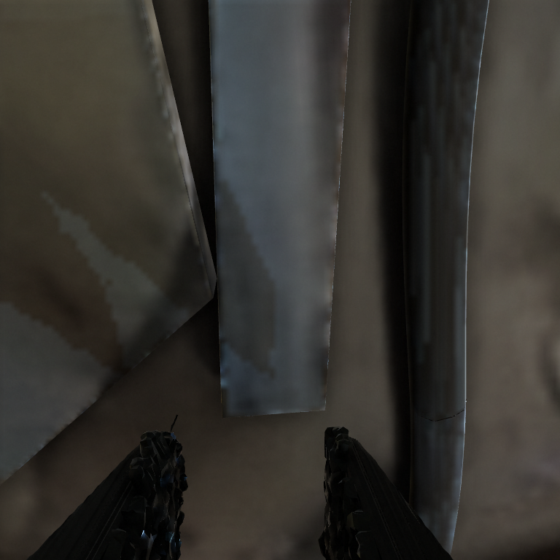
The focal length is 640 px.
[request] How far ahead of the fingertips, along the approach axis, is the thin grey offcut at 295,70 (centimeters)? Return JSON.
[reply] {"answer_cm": 1.5}
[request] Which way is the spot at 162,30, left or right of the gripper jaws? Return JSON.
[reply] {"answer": "left"}
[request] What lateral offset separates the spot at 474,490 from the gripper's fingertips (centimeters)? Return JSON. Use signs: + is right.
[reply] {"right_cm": 4.4}
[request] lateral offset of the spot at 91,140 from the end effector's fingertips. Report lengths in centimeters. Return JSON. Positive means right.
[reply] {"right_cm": -2.1}
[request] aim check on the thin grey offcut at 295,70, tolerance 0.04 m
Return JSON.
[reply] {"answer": false}
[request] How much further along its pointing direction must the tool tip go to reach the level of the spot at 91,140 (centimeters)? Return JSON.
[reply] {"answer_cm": 1.5}
